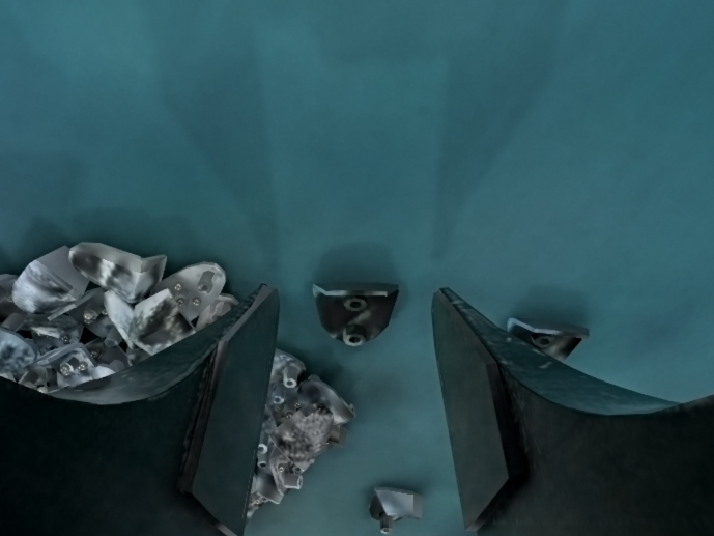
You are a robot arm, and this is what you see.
lens-to-point at x=502, y=525 distance:
9.8 centimetres
range to the gray cap @ x=40, y=285:
14.5 centimetres
range to the point at x=525, y=375:
8.4 centimetres
the point at x=220, y=281 camera distance:
15.7 centimetres
the point at x=22, y=217 observed depth:
14.2 centimetres
the point at x=569, y=38 depth from viewpoint:
11.7 centimetres
the point at x=476, y=507 z distance from camera:
10.7 centimetres
